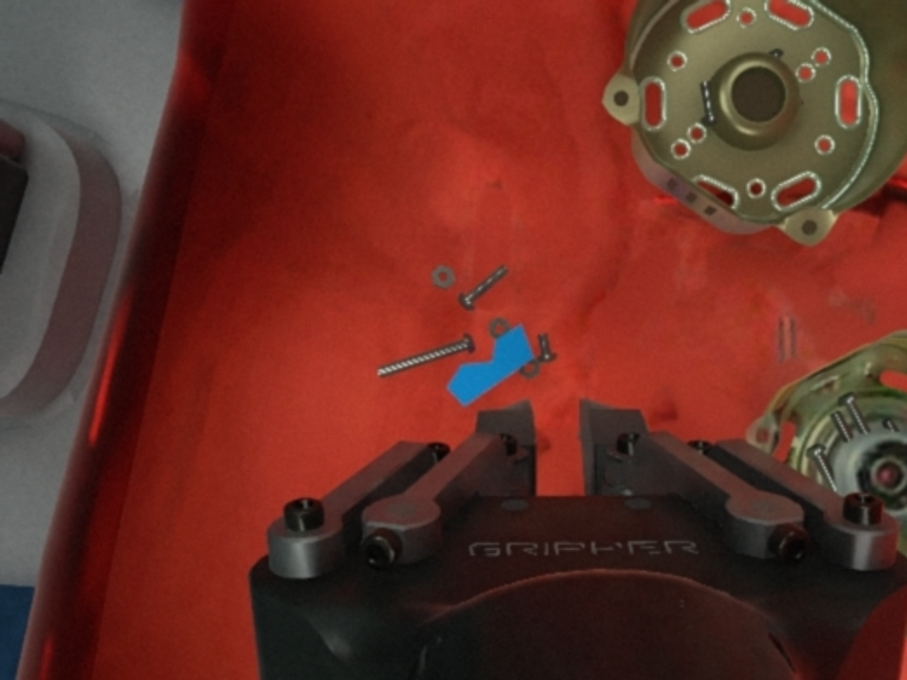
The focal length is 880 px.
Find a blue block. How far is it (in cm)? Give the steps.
Position in the image: (462, 387)
Endpoints: (451, 393), (526, 340)
Span in pixels = sqrt((526 - 451)^2 + (393 - 340)^2) = 92 px
Real span: about 2.6 cm
Depth = focal length * real span / span in pixels = 880 * 2.6 / 92 = 24.9 cm
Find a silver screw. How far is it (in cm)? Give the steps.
Position in the image: (439, 351)
Endpoints: (378, 368), (474, 341)
Span in pixels = sqrt((474 - 378)^2 + (368 - 341)^2) = 100 px
Real span: about 2.9 cm
Depth = focal length * real span / span in pixels = 880 * 2.9 / 100 = 25.5 cm
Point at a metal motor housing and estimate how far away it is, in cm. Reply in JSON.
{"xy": [881, 58], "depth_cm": 25.2}
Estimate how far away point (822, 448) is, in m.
0.256
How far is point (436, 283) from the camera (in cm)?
25.4
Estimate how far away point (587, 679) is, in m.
0.076
